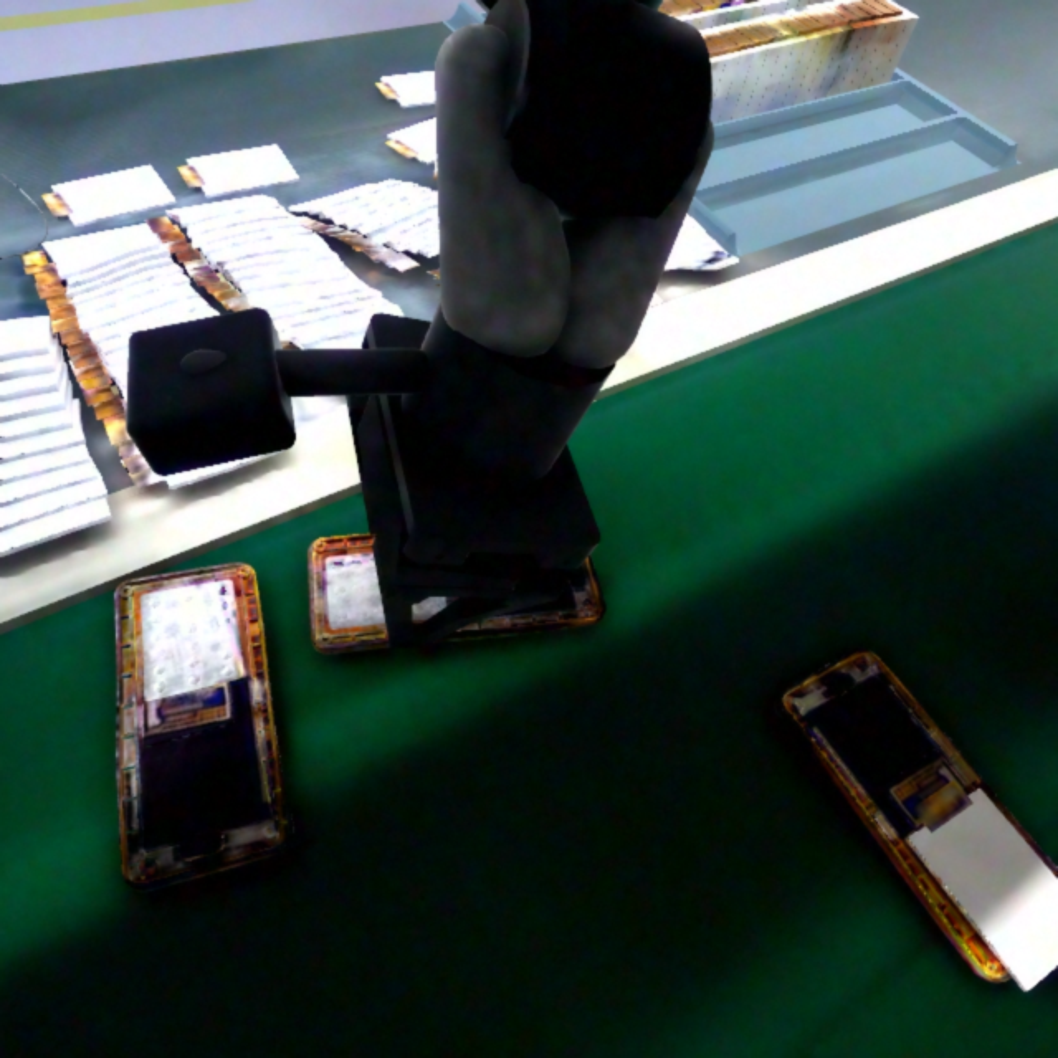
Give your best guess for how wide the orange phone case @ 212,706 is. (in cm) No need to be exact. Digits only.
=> 5
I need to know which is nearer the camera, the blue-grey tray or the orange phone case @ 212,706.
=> orange phone case
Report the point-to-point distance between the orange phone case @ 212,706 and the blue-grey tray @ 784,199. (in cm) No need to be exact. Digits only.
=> 50
